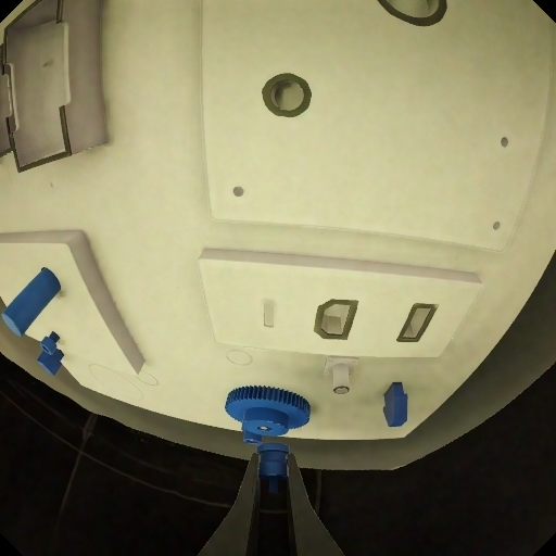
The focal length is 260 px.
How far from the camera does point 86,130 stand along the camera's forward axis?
0.200ft

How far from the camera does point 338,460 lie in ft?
0.992

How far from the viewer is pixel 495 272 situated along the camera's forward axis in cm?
8.9

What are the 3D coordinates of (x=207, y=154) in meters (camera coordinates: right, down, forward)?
(-0.020, -0.036, 0.068)

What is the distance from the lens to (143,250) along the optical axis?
10.3cm

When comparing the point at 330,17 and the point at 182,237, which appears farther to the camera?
the point at 182,237

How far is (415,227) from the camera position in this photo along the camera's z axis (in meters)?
0.075

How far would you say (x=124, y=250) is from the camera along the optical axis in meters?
0.105

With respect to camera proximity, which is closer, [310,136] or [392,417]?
[310,136]

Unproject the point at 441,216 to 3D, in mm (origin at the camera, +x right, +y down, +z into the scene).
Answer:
(53, -20, 71)

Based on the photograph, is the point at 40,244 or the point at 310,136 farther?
the point at 40,244

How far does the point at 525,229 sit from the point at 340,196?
87mm

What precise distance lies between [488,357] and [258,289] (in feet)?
0.555

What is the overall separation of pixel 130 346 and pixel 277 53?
0.169 metres

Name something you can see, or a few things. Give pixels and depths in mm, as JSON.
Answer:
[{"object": "blue stepped cylinder", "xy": [268, 465], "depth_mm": 88}]

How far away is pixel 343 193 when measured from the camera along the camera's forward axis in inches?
2.82

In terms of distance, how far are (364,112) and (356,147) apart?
0.010 m

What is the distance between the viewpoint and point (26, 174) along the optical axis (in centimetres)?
8.1
